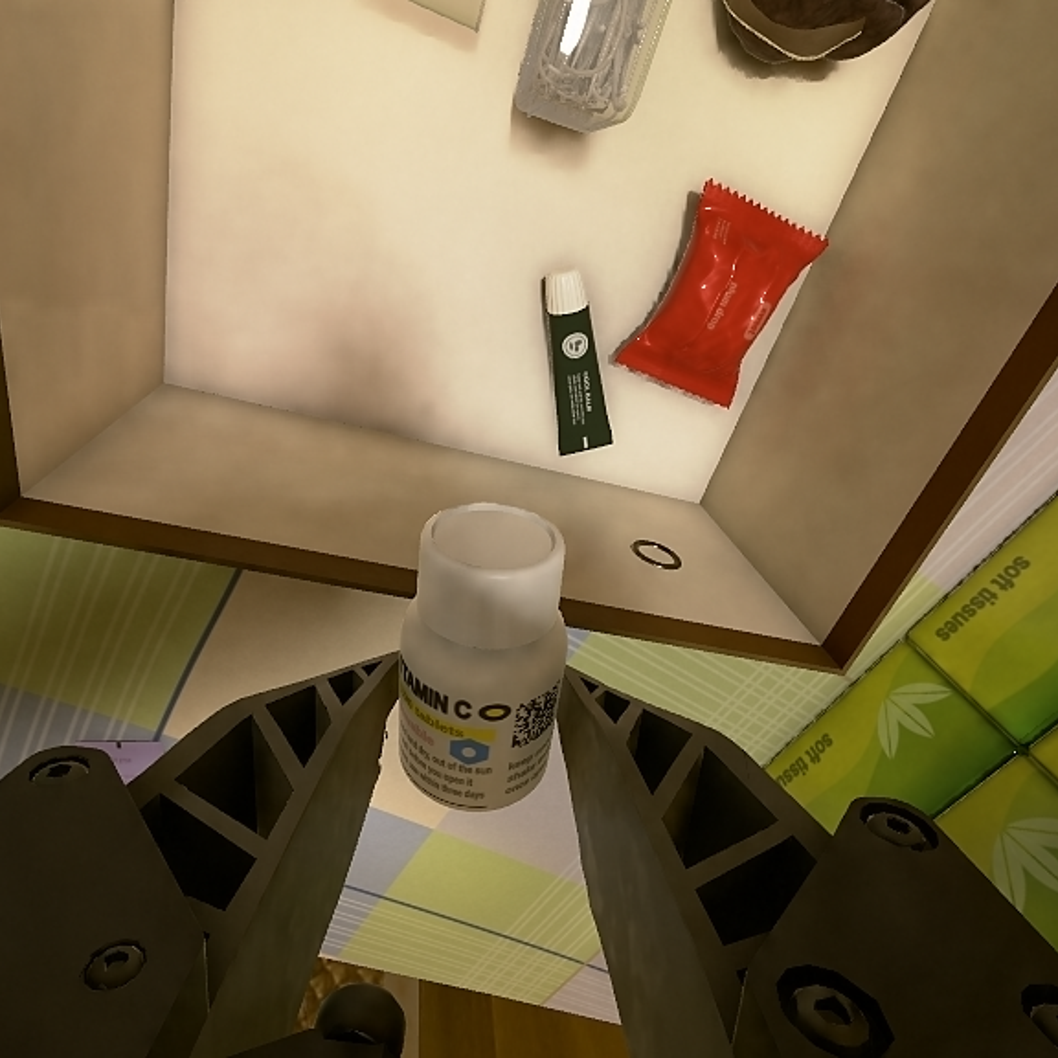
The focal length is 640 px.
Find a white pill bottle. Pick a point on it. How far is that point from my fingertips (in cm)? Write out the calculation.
Where the fingertips would meet: pixel (479, 669), depth ≈ 11.9 cm
White pill bottle: pixel (493, 742), depth ≈ 10.1 cm
Forward = object depth - fingertip depth = 10.1 - 11.9 = -1.8 cm
Right of the fingertips ≈ 0.2 cm
Down from the fingertips ≈ 0.8 cm
Straight-line distance = sqrt(forward^2 + right^2 + down^2) = sqrt((-1.8)^2 + 0.2^2 + 0.8^2) = 2.0 cm
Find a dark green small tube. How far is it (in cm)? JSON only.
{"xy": [570, 386], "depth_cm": 25.6}
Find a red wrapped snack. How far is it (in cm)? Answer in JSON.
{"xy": [761, 252], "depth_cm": 22.9}
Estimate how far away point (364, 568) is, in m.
0.17
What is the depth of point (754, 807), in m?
0.07
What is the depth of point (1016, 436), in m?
0.30
